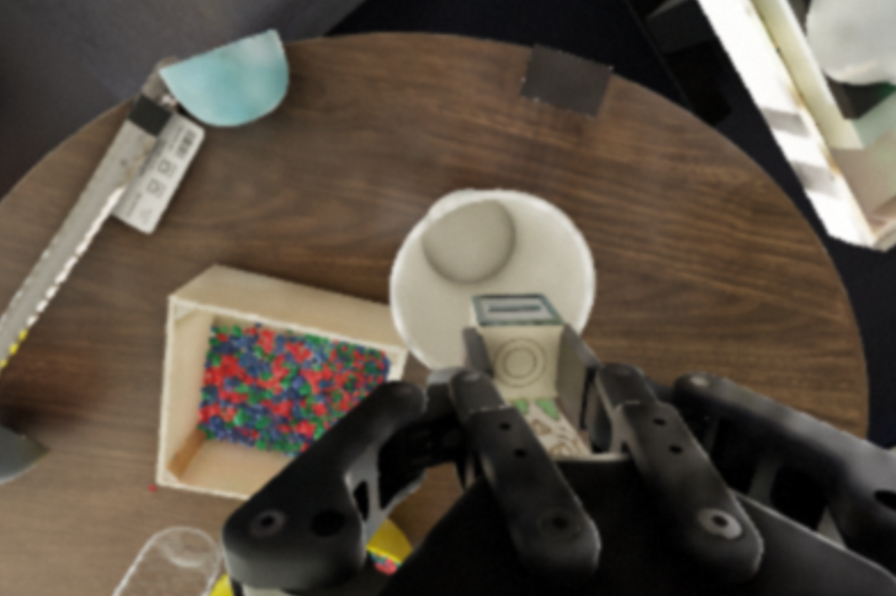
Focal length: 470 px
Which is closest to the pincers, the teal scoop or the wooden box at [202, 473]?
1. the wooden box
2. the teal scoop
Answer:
2
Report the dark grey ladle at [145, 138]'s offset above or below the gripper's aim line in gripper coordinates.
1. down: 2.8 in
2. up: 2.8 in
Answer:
2
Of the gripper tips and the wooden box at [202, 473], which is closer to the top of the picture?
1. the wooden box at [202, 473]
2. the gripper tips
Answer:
2
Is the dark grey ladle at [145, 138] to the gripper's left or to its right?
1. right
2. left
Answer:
2
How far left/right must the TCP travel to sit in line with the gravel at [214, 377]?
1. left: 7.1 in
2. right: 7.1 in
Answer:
1
